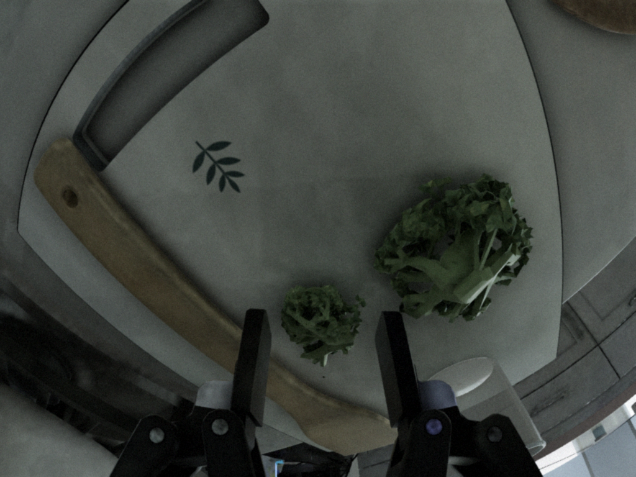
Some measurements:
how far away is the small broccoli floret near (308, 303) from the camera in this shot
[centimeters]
9.8
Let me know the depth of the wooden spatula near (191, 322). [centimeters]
11.7
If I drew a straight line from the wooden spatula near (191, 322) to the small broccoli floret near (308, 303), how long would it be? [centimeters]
5.5
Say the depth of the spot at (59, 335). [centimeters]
13.8
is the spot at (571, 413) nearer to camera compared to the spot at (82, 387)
no
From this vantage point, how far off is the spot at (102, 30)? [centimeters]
6.1
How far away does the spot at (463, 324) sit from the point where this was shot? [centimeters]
13.7
